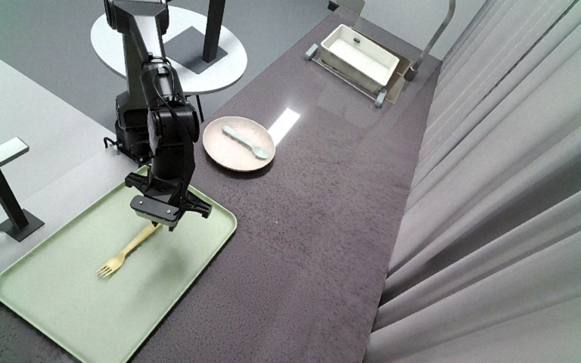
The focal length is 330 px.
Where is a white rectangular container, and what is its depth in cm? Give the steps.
Location: (370, 62)
Edges: (326, 38), (387, 82)
Size in pixels = √((387 − 326)² + (82 − 38)²) = 75 px
True size ≈ 31.2 cm
Distance = focal length × true size / size in pixels = 330 × 31.2 / 75 = 137.3 cm
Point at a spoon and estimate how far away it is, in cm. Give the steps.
Location: (256, 152)
Edges: (221, 127), (268, 158)
Size in pixels = √((268 − 221)² + (158 − 127)²) = 56 px
True size ≈ 15.6 cm
Distance = focal length × true size / size in pixels = 330 × 15.6 / 56 = 91.9 cm
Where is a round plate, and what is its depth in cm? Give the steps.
Location: (225, 146)
Edges: (203, 144), (274, 144)
Size in pixels = 274 − 203 = 71 px
True size ≈ 19.3 cm
Distance = focal length × true size / size in pixels = 330 × 19.3 / 71 = 89.7 cm
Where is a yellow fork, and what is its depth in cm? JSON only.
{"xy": [118, 258], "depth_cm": 62.9}
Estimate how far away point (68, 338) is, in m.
0.536
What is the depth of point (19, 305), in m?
0.542
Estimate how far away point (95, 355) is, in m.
0.533
